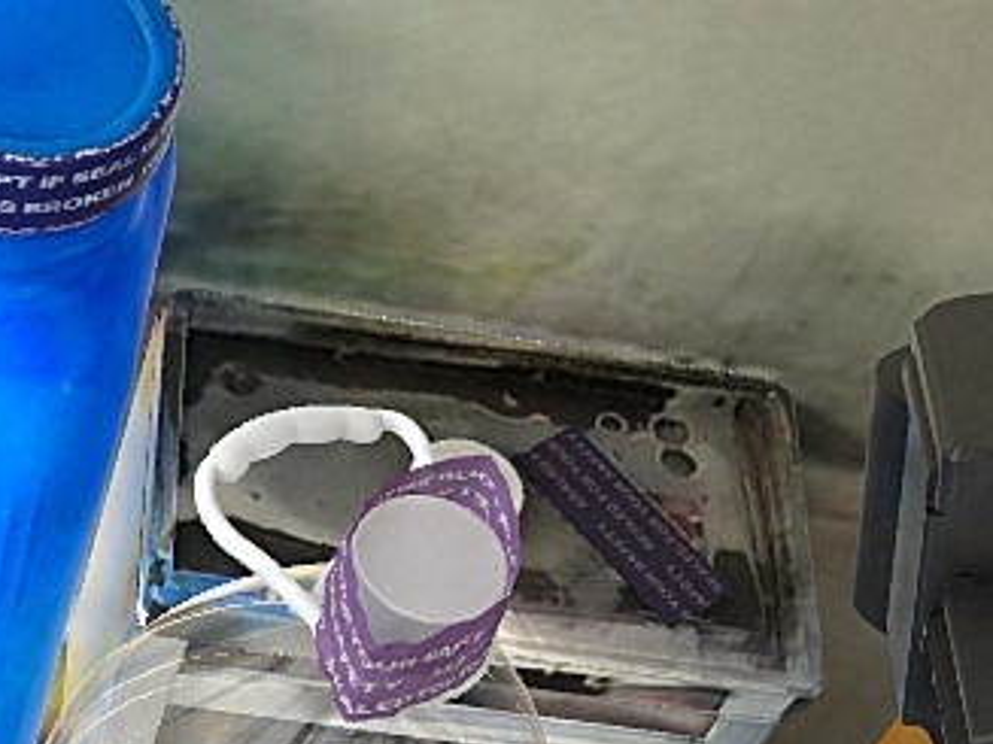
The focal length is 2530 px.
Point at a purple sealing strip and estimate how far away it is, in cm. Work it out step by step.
Position in the image: (578, 484)
Edge pixels: (543, 442), (702, 610)
Span in the image = √((702 − 543)² + (610 − 442)²) = 231 px
Actual span ≈ 9.5 cm
Distance from the camera = focal length × actual span ÷ span in the image = 2530 × 9.5 ÷ 231 = 104.0 cm
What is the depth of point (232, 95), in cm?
96.7
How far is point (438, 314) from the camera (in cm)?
105.6
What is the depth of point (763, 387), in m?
1.05
